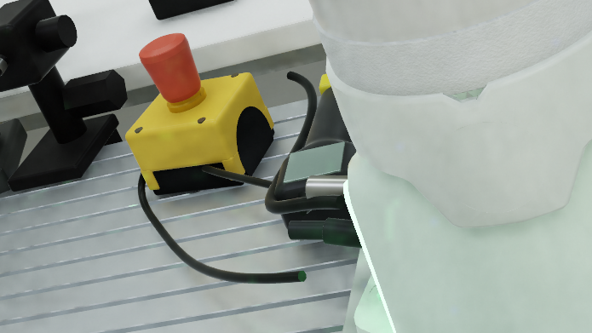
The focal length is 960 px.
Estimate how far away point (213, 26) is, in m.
0.811
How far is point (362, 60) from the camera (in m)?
0.326
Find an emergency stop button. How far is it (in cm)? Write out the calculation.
Location: (180, 134)
Endpoints: (189, 45), (206, 189)
Span in pixels = √((206 - 189)² + (189 - 45)²) = 145 px
Actual span ≈ 9.8 cm
Depth = focal length · actual span / span in pixels = 960 · 9.8 / 145 = 64.9 cm
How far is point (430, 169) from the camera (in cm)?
32.9
